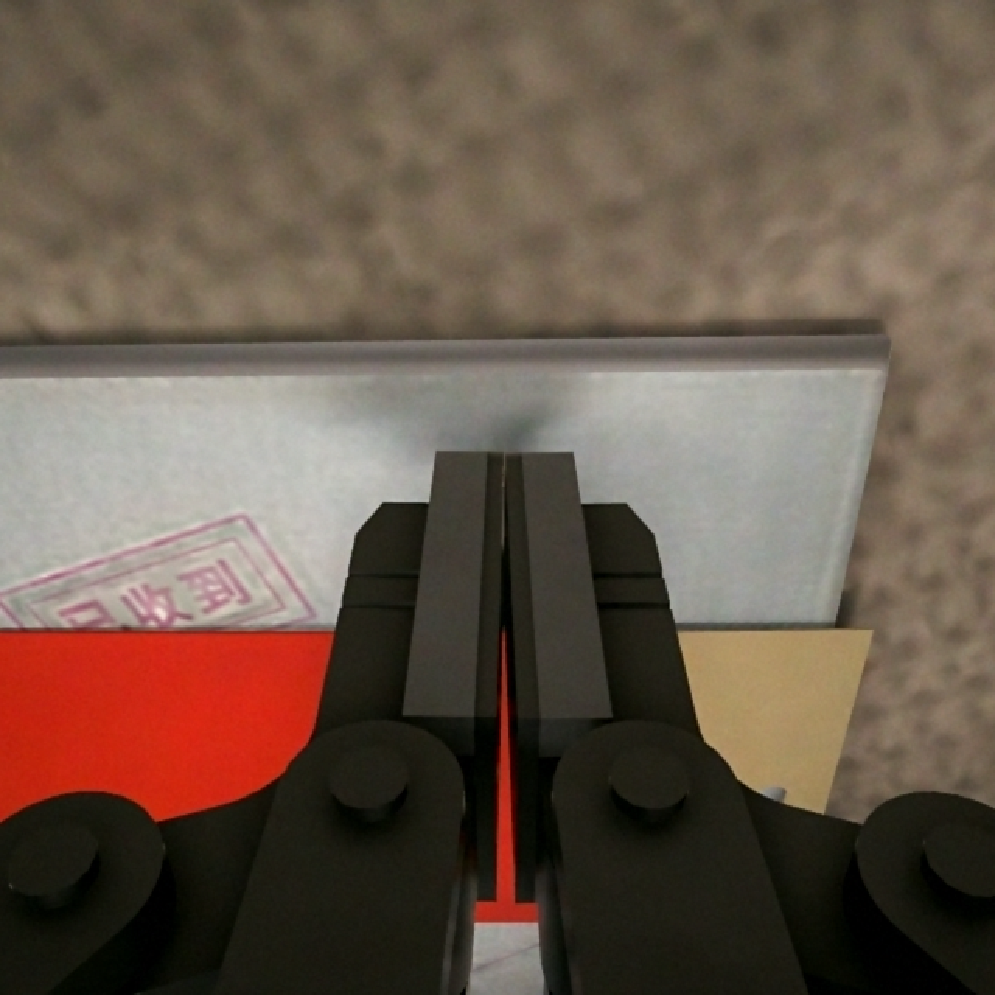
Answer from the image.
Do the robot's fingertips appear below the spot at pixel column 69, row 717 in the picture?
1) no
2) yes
1
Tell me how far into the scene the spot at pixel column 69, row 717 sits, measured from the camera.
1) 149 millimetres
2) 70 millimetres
1
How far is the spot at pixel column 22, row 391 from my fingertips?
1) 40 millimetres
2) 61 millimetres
2
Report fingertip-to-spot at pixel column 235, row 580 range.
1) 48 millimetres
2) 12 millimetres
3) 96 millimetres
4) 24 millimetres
1
